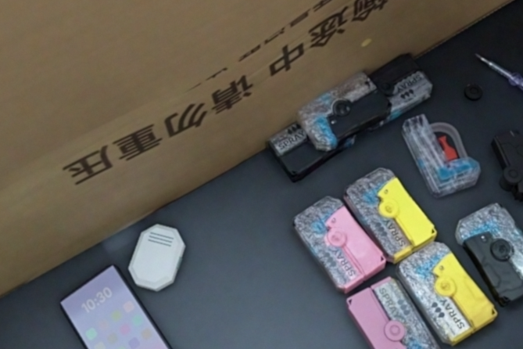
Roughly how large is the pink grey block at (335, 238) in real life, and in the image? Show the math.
Physical span ~ 9.2 cm
Opposite edges: (312, 205), (365, 280)
Span in pixels = sqrt((365 - 312)**2 + (280 - 205)**2) = 92 px
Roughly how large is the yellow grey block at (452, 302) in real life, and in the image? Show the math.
Physical span ~ 9.2 cm
Opposite edges: (417, 251), (473, 332)
Span in pixels = sqrt((473 - 417)**2 + (332 - 251)**2) = 98 px
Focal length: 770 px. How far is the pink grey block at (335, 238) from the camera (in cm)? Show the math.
Distance = focal length * physical span / span in pixels = 770 * 9.2 / 92 = 77.0 cm
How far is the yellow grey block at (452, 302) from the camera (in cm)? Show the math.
Distance = focal length * physical span / span in pixels = 770 * 9.2 / 98 = 72.3 cm
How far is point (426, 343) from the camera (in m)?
0.728
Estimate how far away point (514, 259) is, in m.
0.757
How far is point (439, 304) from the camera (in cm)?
74.4
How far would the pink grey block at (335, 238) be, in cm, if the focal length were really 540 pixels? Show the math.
Distance = focal length * physical span / span in pixels = 540 * 9.2 / 92 = 54.0 cm
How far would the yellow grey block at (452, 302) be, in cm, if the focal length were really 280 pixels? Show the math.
Distance = focal length * physical span / span in pixels = 280 * 9.2 / 98 = 26.3 cm
